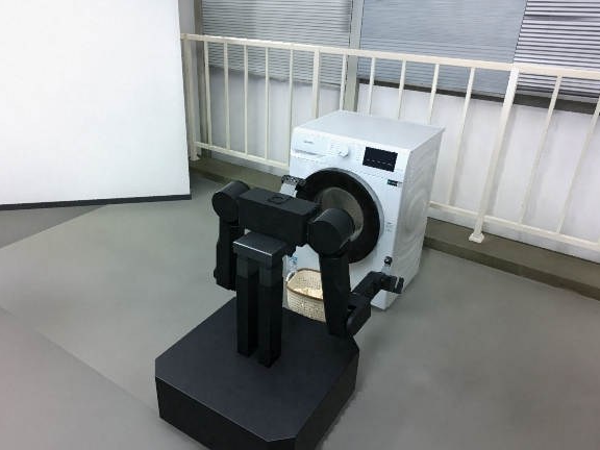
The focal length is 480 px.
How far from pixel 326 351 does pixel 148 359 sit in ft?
2.686

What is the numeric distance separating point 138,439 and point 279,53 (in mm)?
2809

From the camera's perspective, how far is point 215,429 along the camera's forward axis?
1.606 meters

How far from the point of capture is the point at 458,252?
302.5 centimetres

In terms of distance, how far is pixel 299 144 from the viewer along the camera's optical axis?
2.389m

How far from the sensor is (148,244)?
9.877 ft

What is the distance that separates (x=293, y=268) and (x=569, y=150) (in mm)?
1704

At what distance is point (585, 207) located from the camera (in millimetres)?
2929

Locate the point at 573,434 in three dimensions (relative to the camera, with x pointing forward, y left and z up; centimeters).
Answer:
(189.3, -102.0, -78.7)

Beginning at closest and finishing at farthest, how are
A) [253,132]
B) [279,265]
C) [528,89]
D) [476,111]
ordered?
[279,265] → [528,89] → [476,111] → [253,132]

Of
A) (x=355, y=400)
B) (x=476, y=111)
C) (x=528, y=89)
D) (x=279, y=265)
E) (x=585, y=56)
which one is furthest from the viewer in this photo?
(x=476, y=111)

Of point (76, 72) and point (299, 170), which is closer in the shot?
point (299, 170)

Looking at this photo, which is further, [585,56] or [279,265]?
[585,56]

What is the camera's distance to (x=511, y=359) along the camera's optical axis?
7.366 ft

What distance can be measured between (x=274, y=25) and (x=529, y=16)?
66.31 inches

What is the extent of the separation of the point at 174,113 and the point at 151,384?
2.007 meters

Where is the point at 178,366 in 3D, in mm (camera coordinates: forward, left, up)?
(1732, 443, -514)

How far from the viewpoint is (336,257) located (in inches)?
61.85

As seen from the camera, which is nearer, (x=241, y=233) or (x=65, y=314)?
(x=241, y=233)

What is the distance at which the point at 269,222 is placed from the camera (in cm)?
161.4

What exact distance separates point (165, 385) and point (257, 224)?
0.657 m

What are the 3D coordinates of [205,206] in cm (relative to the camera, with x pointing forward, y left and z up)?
(354.6, 70.2, 13.5)

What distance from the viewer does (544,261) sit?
2.889m
